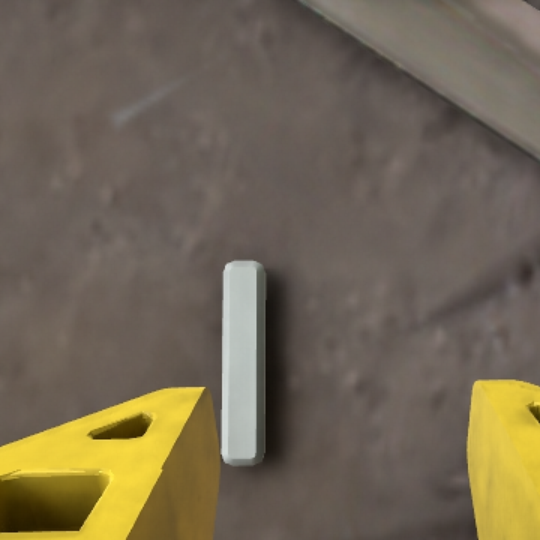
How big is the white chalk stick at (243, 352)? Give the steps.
Physical span: about 3.4 cm
Edges: (243, 261), (243, 464)
Span in the image = 464 - 261 = 203 px
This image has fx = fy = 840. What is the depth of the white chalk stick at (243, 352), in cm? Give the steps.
Distance from the camera = focal length * physical span / span in the image = 840 * 3.4 / 203 = 14.1 cm
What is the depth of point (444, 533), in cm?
14.6
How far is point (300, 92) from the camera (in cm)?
15.6
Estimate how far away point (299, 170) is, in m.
0.154
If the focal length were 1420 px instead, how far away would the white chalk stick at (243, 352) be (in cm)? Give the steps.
Distance from the camera = focal length * physical span / span in the image = 1420 * 3.4 / 203 = 23.8 cm
